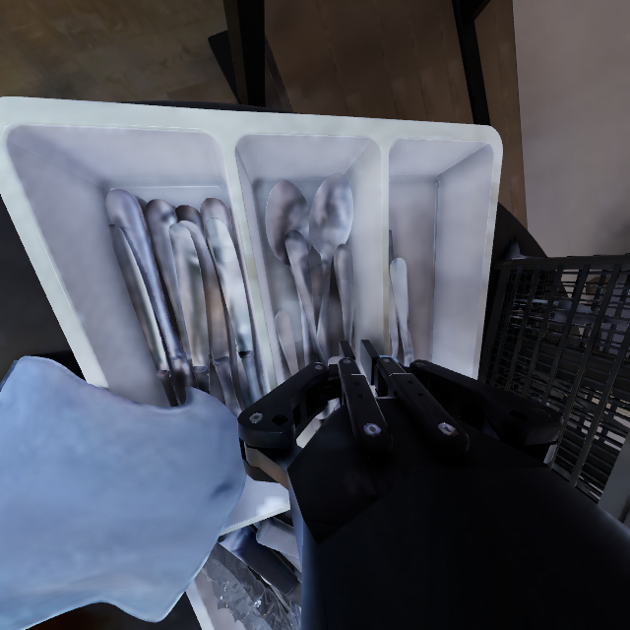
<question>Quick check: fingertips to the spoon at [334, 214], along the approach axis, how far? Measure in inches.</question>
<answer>0.7 in.</answer>
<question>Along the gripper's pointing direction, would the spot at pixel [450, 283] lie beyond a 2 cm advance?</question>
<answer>Yes.</answer>
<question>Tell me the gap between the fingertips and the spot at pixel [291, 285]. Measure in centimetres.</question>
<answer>7.8 cm.</answer>
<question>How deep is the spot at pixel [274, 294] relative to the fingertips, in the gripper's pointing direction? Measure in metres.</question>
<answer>0.006 m.</answer>
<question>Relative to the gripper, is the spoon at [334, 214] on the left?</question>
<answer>Yes.</answer>
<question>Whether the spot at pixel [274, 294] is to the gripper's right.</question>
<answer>No.</answer>
